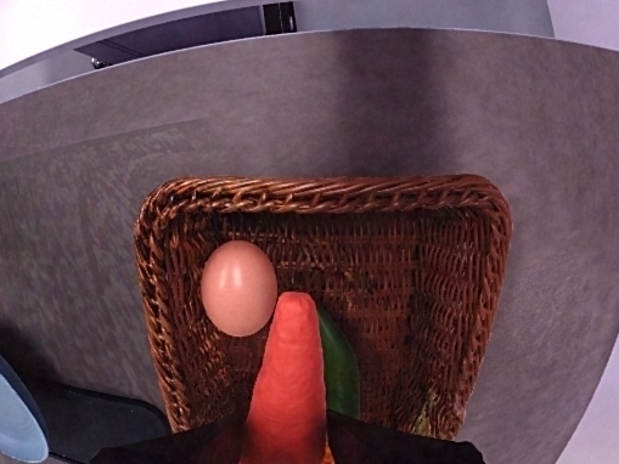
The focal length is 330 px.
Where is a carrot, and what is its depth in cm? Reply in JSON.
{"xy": [274, 442], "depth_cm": 10.3}
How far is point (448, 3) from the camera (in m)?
0.889
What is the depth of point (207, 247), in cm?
19.5
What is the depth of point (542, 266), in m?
0.229
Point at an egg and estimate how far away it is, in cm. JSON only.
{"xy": [248, 277], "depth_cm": 16.7}
